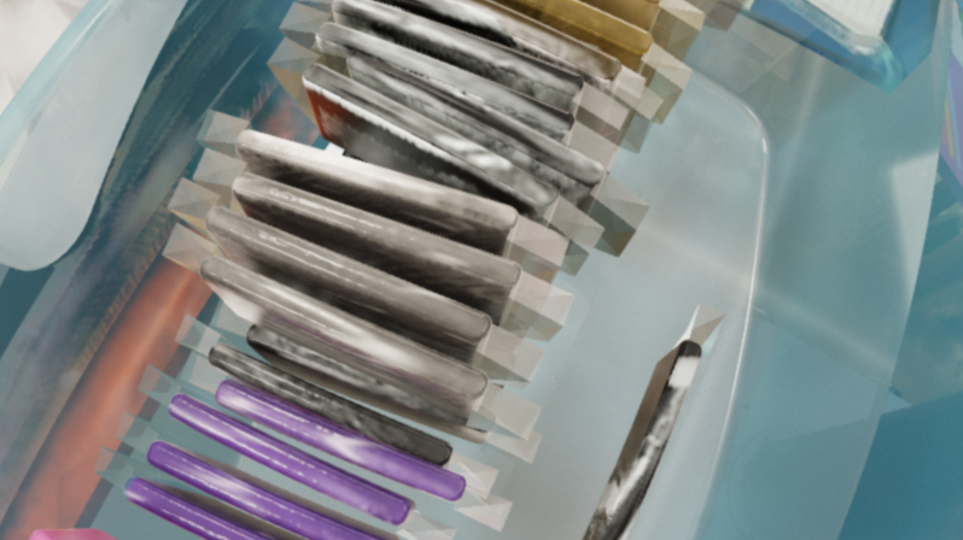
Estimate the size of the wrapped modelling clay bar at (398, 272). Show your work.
True size: about 9.2 cm
Edge pixels: (194, 174), (540, 341)
Apparent size = sqrt((540 - 194)^2 + (341 - 174)^2) = 384 px
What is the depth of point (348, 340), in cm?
13.9
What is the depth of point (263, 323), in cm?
16.4
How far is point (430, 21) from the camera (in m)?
0.16
